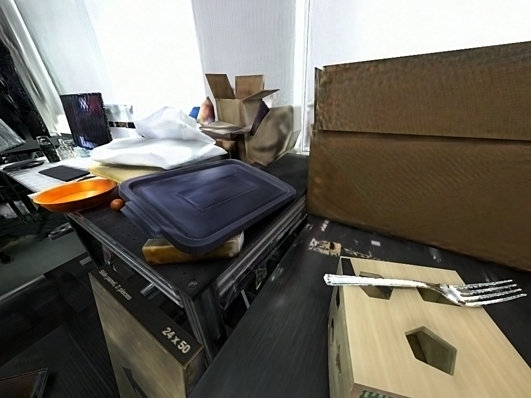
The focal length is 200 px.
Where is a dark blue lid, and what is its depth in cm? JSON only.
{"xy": [241, 189], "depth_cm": 51.4}
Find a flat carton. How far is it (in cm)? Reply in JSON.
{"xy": [170, 368], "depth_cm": 38.3}
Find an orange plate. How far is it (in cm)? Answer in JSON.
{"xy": [52, 201], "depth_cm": 56.6}
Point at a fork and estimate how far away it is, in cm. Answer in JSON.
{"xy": [343, 279], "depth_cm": 24.2}
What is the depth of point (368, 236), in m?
0.531
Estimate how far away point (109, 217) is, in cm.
51.8
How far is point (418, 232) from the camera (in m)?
0.485
